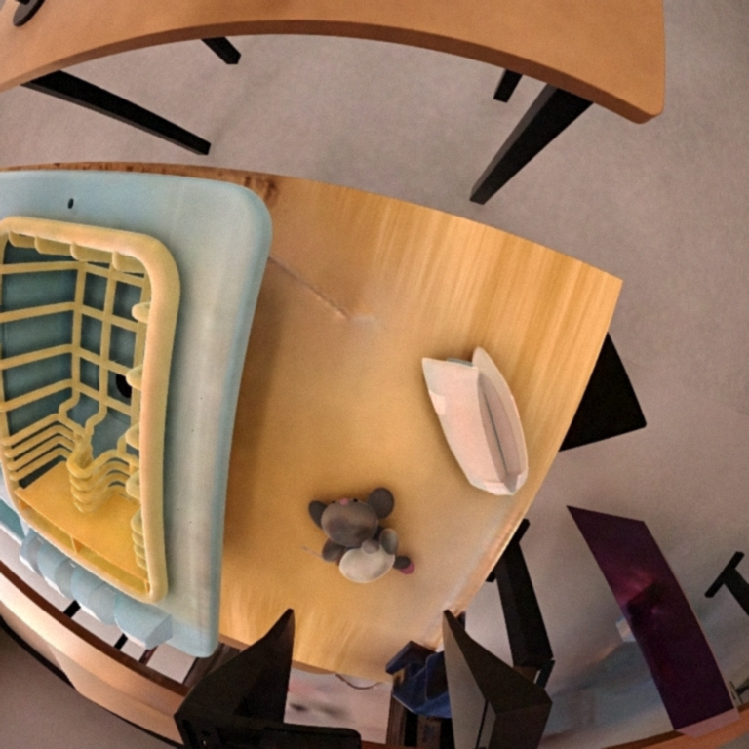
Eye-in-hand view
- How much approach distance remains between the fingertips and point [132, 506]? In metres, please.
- About 0.020 meters.
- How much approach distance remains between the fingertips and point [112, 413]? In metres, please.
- About 0.028 meters.
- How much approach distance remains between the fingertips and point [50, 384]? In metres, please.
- About 0.007 meters.
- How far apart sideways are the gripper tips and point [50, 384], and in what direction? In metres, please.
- 0.200 meters to the left, roughly.
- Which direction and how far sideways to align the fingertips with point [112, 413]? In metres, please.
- That's 0.159 meters to the left.
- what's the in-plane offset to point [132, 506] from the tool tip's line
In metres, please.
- 0.140 meters to the left and 0.045 meters up, roughly.
